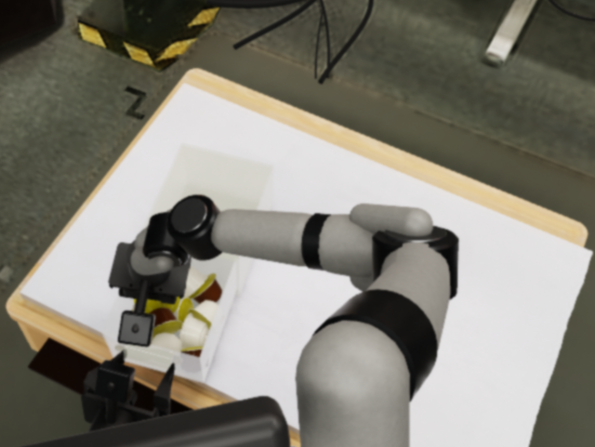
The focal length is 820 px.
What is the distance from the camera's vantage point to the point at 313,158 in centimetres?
144.9

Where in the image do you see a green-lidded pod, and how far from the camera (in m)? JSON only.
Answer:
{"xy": [213, 290], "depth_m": 1.245}

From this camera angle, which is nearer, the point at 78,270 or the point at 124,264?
the point at 124,264

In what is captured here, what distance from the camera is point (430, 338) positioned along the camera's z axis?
0.627 metres

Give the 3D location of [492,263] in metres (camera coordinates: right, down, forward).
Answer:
(0.324, 0.066, 1.347)

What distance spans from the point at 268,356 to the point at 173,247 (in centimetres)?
31.9

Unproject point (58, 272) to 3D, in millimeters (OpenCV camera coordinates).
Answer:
(-378, 77, 1303)

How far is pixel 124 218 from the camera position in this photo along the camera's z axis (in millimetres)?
1363

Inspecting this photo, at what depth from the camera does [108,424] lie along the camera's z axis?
40.92 inches

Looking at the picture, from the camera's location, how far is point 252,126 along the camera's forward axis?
148.2 centimetres

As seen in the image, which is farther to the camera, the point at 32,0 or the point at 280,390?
the point at 32,0

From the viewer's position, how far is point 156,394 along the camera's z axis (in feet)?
3.510

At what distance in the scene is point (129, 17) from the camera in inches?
96.29

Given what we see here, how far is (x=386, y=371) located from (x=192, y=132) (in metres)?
0.974

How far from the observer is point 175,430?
1.554ft

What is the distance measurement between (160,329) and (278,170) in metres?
0.393

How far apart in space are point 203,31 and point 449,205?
128.1 centimetres

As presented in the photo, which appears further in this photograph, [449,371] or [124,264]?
[449,371]
